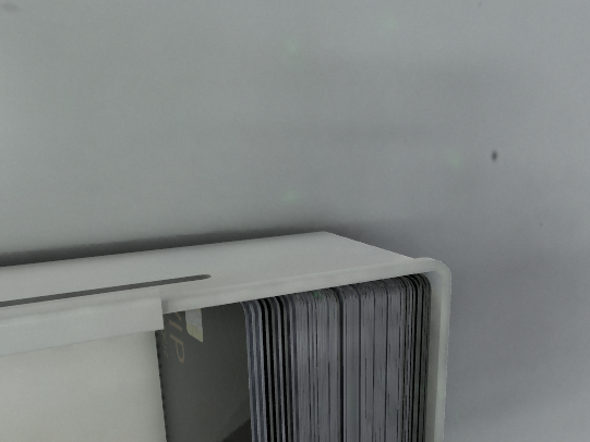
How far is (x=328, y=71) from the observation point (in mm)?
166

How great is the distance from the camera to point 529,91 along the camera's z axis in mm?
195

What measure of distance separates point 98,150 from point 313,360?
0.284 ft

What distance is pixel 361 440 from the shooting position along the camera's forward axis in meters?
0.131

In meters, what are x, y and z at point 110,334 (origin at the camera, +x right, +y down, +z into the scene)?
(-0.035, 0.022, 0.098)

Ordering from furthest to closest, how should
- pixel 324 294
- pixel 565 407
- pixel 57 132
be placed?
pixel 565 407 > pixel 57 132 > pixel 324 294

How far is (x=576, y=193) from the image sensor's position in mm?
215

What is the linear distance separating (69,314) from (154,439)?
0.092 m

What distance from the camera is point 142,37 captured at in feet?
0.480

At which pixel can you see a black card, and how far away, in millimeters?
[273, 376], 121 millimeters

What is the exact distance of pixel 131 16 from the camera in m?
0.145

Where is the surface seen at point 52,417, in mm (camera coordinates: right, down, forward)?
(-73, 60, 156)

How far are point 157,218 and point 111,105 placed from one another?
35 mm

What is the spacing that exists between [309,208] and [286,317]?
0.203ft

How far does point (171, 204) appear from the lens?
0.519ft

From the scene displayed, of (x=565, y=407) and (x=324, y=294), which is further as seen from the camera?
(x=565, y=407)

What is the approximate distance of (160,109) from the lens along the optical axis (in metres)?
0.152

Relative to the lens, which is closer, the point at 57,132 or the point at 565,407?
the point at 57,132
